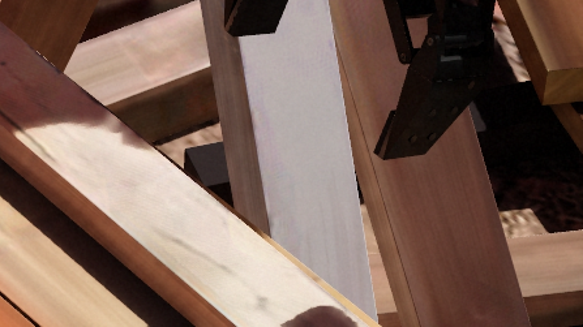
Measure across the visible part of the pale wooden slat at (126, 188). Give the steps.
Real span ≈ 5.2 cm
Edges: (90, 234), (157, 152)
Span in the image = √((157 − 90)² + (234 − 152)²) = 106 px
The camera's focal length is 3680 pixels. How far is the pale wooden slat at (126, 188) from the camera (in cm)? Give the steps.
Distance from the camera = focal length × real span ÷ span in the image = 3680 × 5.2 ÷ 106 = 180.5 cm
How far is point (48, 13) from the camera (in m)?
2.517
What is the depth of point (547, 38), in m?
2.742
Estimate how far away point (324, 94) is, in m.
2.121
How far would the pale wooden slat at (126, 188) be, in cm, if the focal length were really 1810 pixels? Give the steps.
Distance from the camera = focal length × real span ÷ span in the image = 1810 × 5.2 ÷ 106 = 88.8 cm
